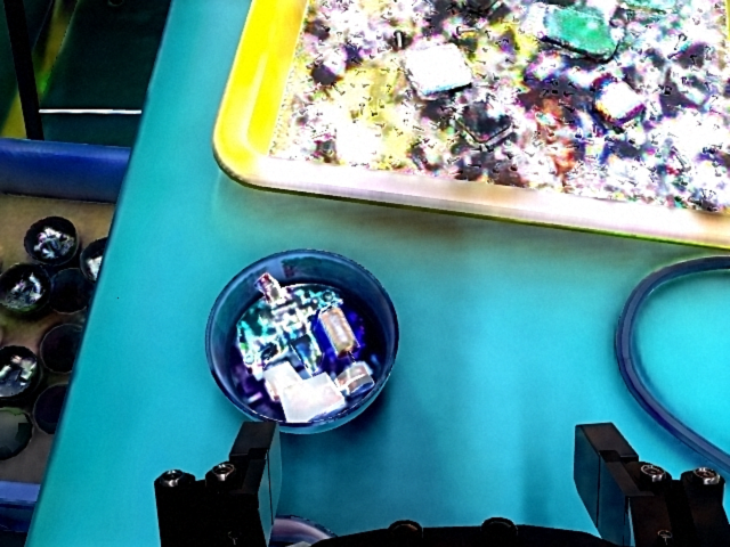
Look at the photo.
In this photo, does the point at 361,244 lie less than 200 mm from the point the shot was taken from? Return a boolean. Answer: False
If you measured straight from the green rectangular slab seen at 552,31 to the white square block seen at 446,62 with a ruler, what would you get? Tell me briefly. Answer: About 52 mm apart.
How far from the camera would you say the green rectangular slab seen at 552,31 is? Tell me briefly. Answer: 336 mm.
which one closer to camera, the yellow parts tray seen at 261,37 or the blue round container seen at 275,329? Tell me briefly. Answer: The blue round container is closest.
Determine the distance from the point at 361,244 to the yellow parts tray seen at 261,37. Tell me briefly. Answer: approx 95 mm
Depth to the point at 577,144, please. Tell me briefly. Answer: Depth: 310 mm.
